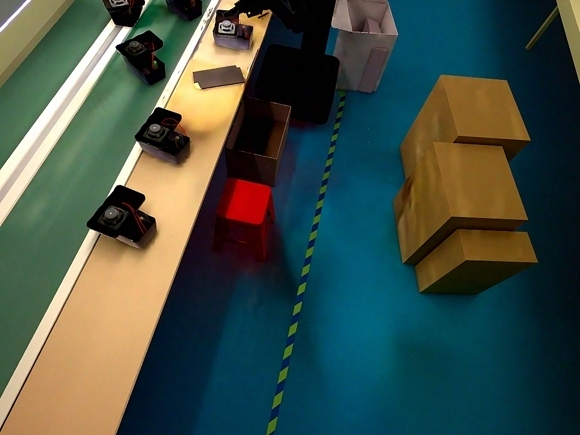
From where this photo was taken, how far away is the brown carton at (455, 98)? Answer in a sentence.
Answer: The camera depth at the brown carton at (455, 98) is 2.31 meters.
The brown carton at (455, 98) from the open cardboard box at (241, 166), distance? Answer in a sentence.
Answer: The distance from the brown carton at (455, 98) to the open cardboard box at (241, 166) is 1.48 meters.
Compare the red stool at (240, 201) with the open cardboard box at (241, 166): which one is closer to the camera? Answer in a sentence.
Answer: Of the red stool at (240, 201) and the open cardboard box at (241, 166), the lower depth value goes to the red stool.
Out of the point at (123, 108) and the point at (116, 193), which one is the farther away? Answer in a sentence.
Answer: Ranking the point at (123, 108) and the point at (116, 193) by depth, the farther comes out as the point at (123, 108).
